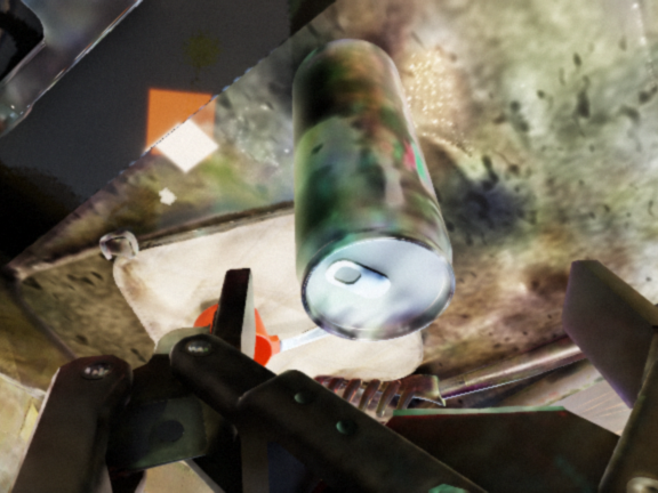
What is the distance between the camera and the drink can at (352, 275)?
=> The drink can at (352, 275) sits about 20.6 centimeters away.
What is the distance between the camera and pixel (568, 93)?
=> Pixel (568, 93) sits about 33.2 centimeters away.
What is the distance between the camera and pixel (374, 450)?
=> Pixel (374, 450) sits about 8.3 centimeters away.
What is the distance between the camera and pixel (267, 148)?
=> Pixel (267, 148) sits about 34.5 centimeters away.
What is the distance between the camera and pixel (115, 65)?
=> Pixel (115, 65) sits about 30.0 centimeters away.
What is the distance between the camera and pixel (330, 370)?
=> Pixel (330, 370) sits about 48.3 centimeters away.
